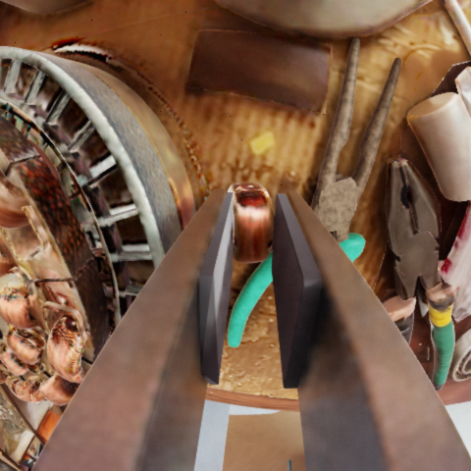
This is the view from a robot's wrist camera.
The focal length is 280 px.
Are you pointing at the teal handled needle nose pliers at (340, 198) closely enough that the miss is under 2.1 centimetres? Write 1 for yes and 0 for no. 0
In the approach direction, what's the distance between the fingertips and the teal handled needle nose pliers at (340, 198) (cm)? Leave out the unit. 2.4
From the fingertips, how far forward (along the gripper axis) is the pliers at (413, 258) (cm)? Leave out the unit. 2.2
